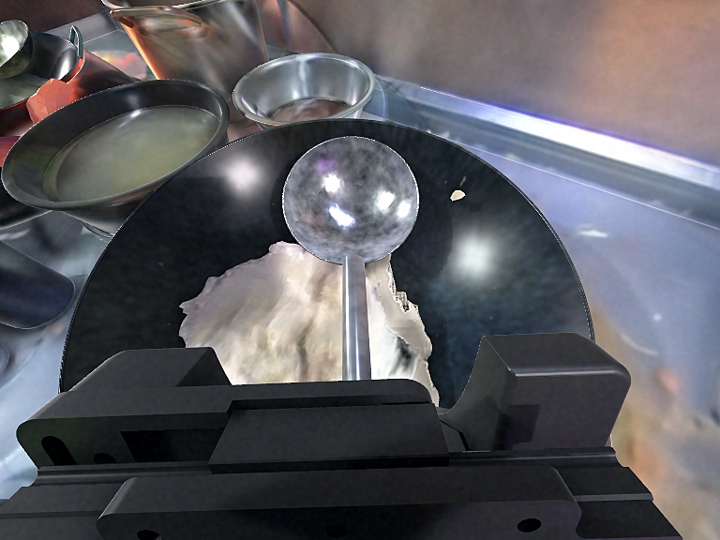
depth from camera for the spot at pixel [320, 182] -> 29 centimeters
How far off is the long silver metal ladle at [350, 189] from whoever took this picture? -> 30 centimeters
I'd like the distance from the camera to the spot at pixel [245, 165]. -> 29 centimeters
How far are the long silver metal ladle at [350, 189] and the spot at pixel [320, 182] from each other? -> 3 centimeters
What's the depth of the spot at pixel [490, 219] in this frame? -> 26 centimeters
